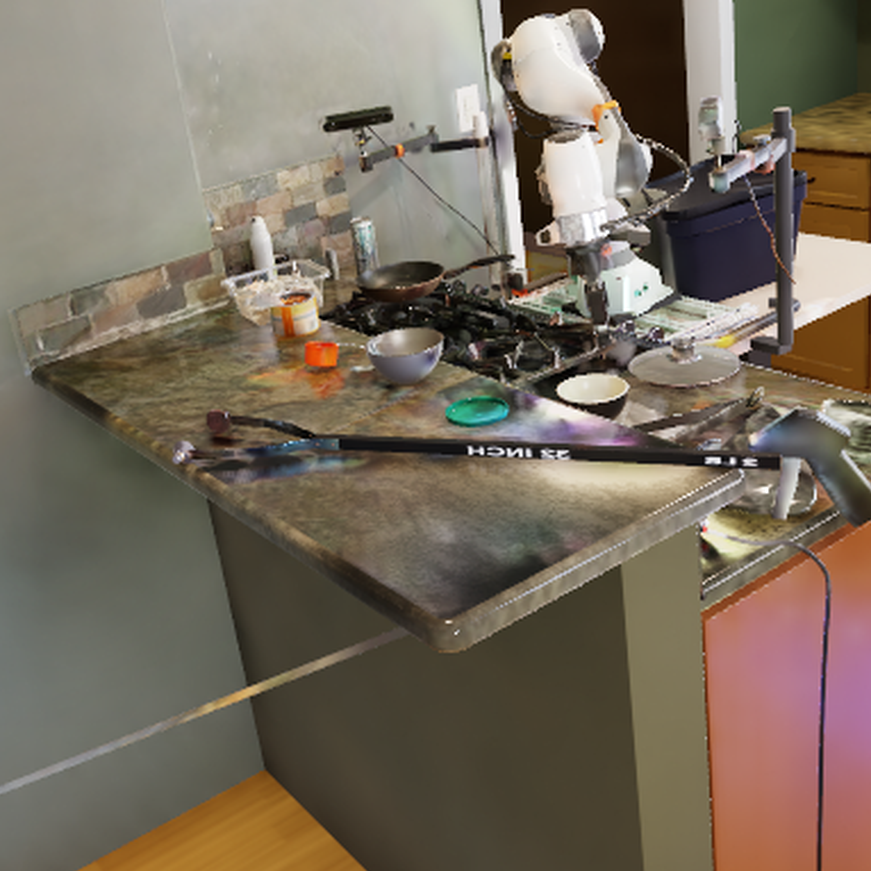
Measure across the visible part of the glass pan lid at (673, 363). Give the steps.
Physical size ~ 18.8 cm
Opposite edges: (630, 363), (740, 363)
Size in pixels = 740 - 630 = 110 px
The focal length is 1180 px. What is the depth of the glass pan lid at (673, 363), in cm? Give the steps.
Depth = focal length * physical size / size in pixels = 1180 * 18.8 / 110 = 201.7 cm
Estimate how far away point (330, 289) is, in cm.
291.2
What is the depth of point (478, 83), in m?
3.209
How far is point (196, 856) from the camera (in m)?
2.463
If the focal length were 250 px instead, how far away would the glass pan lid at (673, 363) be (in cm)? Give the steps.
Depth = focal length * physical size / size in pixels = 250 * 18.8 / 110 = 42.7 cm
